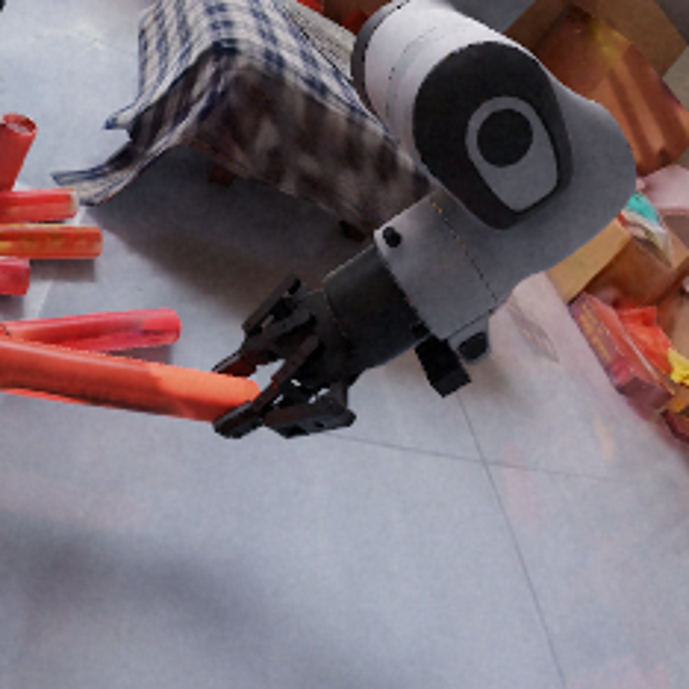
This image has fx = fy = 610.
Prompt: What is the distance between the camera and the short red candle @ 13,272?
Response: About 48.9 cm.

Prompt: Estimate the distance between the camera and point 257,319.
Response: About 46.5 cm.

Prompt: Point 287,675 is less than 100 cm from camera, true? Answer yes or no.
Response: Yes.

Prompt: I'd like the distance from the camera to point 481,216.
Response: About 34.2 cm.

